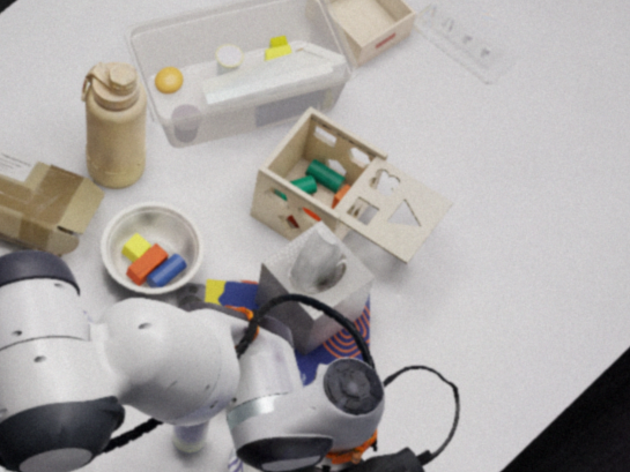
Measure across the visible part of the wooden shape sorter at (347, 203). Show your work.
Real span ≈ 25.5 cm
Edges: (270, 153), (418, 248)
Span in the image = √((418 - 270)² + (248 - 153)²) = 176 px
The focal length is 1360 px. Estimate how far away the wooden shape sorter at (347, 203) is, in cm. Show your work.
Distance = focal length · real span / span in the image = 1360 · 25.5 / 176 = 197.0 cm
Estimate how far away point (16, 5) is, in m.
2.324
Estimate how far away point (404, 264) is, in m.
2.095
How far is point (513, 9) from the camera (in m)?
2.320
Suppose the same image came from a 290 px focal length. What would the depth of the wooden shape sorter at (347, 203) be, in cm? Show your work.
Distance = focal length · real span / span in the image = 290 · 25.5 / 176 = 42.0 cm
